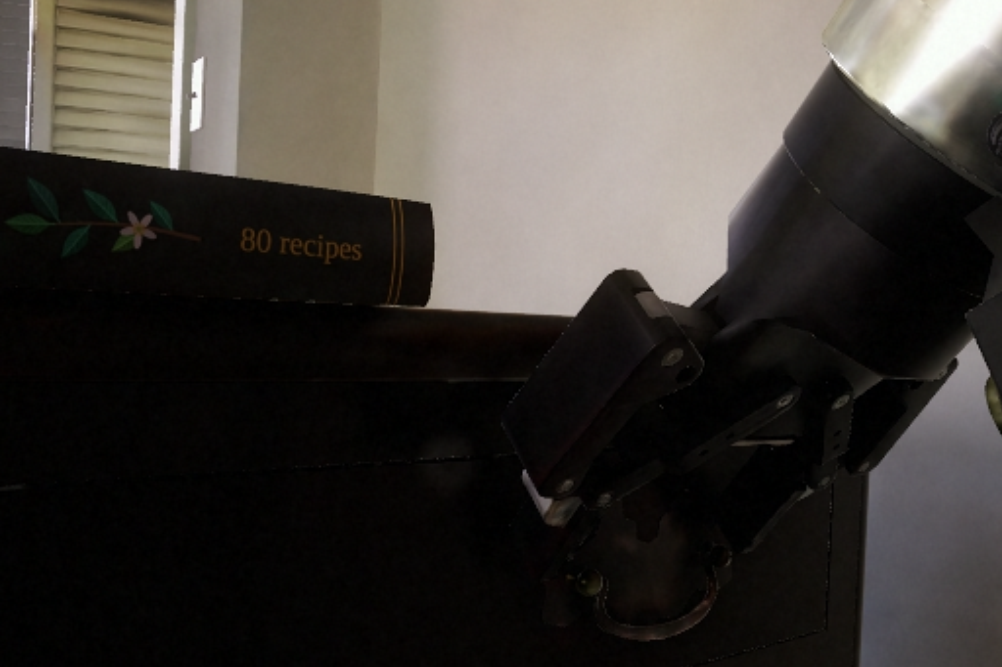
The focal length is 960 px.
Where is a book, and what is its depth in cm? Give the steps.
Pixel: (173, 225)
Edge pixels: (212, 297), (219, 174)
Apparent size = sqrt((219 - 212)^2 + (297 - 174)^2) = 123 px
Real size: about 2.7 cm
Distance from the camera = focal length * real size / apparent size = 960 * 2.7 / 123 = 21.1 cm
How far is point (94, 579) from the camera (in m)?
0.228
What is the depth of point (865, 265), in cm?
22.9
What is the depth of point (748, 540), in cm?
34.9
